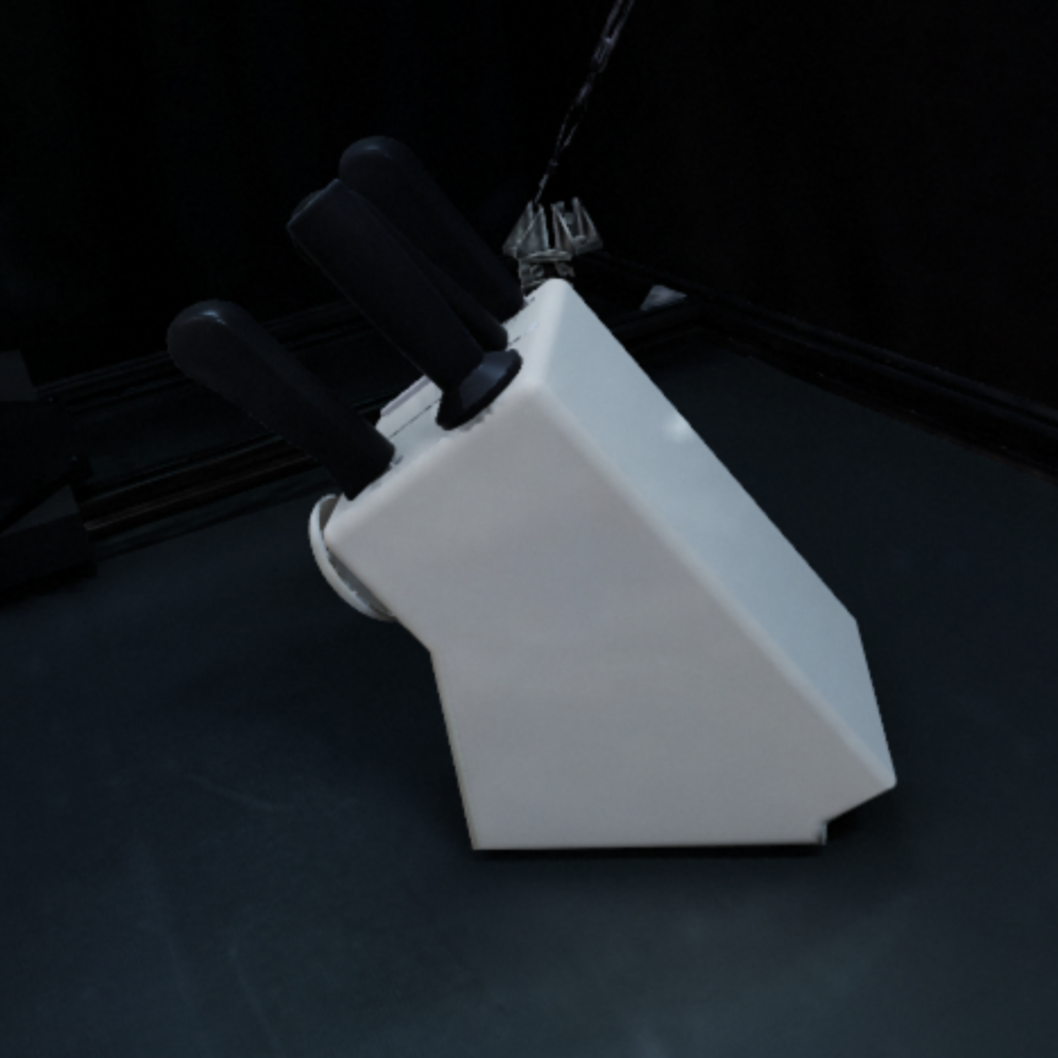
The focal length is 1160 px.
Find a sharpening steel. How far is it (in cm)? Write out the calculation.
Position in the image: (318, 229)
Opposite edges: (301, 212), (492, 403)
Apparent size = √((492 − 301)² + (403 − 212)²) = 270 px
Physical size ≈ 5.4 cm
Depth = focal length × physical size ÷ apparent size = 1160 × 5.4 ÷ 270 = 23.2 cm
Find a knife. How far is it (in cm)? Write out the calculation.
Position in the image: (313, 427)
Opposite edges: (182, 312), (371, 482)
Apparent size = √((371 − 182)² + (482 − 312)²) = 254 px
Physical size ≈ 5.4 cm
Depth = focal length × physical size ÷ apparent size = 1160 × 5.4 ÷ 254 = 24.7 cm
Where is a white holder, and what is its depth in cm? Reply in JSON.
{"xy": [662, 572], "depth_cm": 25.8}
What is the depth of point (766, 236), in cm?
58.3
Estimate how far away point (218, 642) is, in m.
0.43
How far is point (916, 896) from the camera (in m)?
0.28
